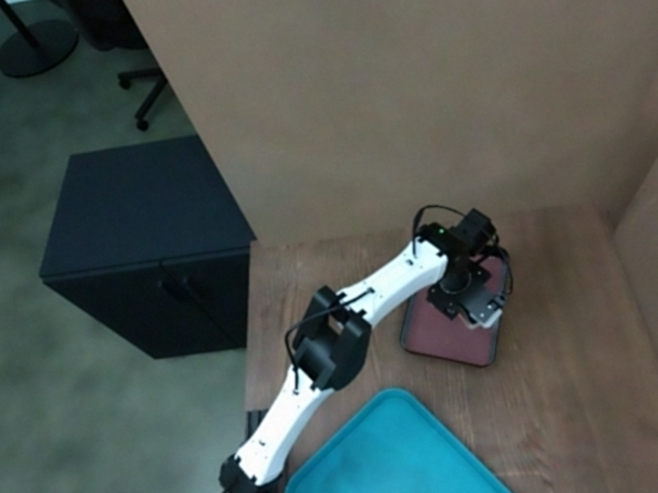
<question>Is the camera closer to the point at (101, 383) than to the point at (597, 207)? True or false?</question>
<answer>False</answer>
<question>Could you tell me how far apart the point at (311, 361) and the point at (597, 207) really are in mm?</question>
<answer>776 millimeters</answer>
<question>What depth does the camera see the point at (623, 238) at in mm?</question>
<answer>987 millimeters</answer>
